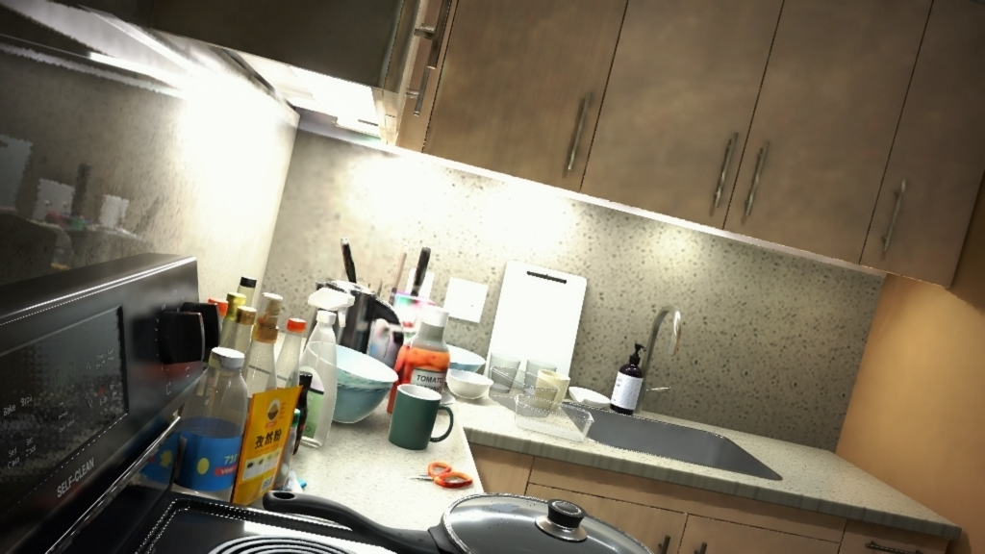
For the cabinet door at (541, 67) versus the green mug at (426, 402), the deeper object is the cabinet door.
Side to side, the width of the green mug at (426, 402) is about 0.12 m.
The distance from the camera to the black frying pan at (383, 535) is 0.81 m.
